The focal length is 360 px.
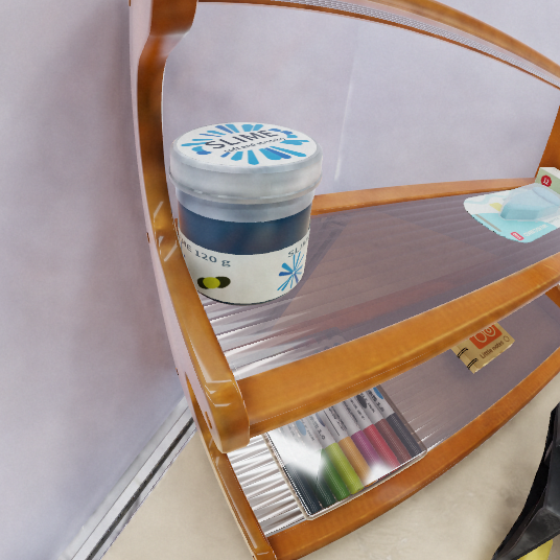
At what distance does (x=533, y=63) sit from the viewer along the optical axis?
0.117 m

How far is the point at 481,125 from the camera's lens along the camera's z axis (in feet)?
1.401

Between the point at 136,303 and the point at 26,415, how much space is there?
10.6cm

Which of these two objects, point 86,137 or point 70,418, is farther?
point 70,418

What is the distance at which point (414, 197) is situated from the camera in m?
0.267

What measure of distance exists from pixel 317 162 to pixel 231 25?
0.516ft

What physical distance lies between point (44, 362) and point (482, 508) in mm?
337

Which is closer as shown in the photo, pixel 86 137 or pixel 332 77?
pixel 86 137

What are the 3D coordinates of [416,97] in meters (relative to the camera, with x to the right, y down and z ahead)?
(0.199, -0.271, 0.451)

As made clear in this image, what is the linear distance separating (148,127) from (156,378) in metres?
0.215

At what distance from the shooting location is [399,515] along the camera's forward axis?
0.724 ft

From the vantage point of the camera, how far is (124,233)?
7.81 inches

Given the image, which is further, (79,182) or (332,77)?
(332,77)

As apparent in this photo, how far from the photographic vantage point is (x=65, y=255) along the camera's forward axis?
16.1 centimetres

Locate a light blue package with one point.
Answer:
(526, 210)

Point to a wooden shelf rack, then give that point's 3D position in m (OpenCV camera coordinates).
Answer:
[311,348], at (0.013, 0.029, 0.147)

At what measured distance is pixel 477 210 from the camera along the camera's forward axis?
26.9 centimetres

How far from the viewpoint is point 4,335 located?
0.136 metres

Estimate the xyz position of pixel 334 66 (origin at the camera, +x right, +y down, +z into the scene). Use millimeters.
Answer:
(69, -278, 401)
